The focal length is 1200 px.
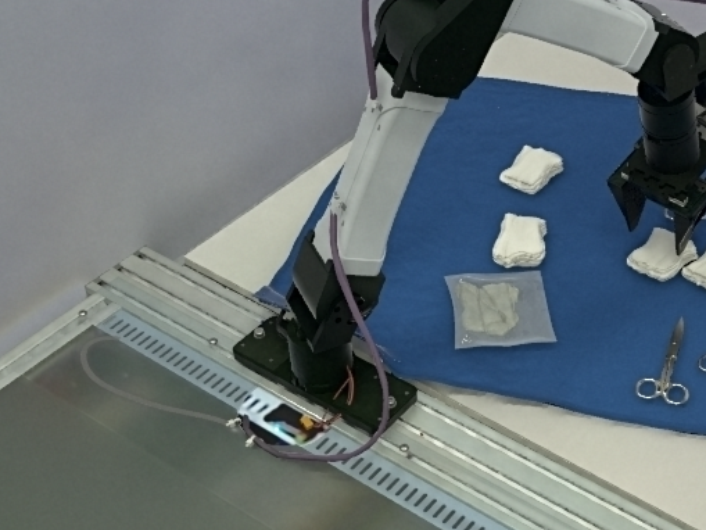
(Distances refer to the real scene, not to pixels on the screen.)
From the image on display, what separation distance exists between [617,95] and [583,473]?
67.9 cm

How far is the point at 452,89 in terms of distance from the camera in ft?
3.400

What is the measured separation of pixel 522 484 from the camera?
3.696ft

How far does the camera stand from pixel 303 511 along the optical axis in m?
1.111

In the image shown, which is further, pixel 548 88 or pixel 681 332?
pixel 548 88

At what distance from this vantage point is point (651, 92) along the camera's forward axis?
3.870 feet

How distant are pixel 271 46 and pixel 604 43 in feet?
1.674

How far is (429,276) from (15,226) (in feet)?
1.459

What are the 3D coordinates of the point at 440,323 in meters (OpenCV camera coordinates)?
(0.095, 0.064, 1.299)

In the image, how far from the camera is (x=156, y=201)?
142.8 centimetres

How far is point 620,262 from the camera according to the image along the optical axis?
1.358 metres

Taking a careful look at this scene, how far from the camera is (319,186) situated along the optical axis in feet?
4.971

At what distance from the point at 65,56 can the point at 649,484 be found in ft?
2.356

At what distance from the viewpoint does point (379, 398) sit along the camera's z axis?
47.17 inches

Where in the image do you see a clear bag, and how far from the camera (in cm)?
[494, 307], 129.6 cm

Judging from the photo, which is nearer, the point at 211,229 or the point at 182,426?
the point at 182,426

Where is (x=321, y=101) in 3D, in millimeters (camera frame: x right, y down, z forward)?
(-41, -215, 1596)

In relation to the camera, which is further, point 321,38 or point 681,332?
point 321,38
